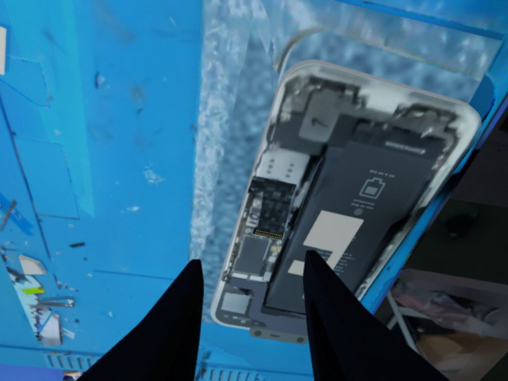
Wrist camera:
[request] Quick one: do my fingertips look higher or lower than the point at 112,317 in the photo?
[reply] Higher.
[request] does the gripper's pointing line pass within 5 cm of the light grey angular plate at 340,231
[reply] Yep.
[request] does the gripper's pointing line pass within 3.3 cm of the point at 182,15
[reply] Nope.
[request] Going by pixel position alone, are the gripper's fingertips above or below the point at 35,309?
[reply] Above.
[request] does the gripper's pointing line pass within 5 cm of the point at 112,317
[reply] Nope.
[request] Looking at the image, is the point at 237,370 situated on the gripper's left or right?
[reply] Left.
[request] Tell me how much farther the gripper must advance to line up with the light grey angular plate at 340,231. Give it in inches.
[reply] About 1.0 in.
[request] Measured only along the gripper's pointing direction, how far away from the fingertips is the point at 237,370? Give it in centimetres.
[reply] About 3.9 cm.
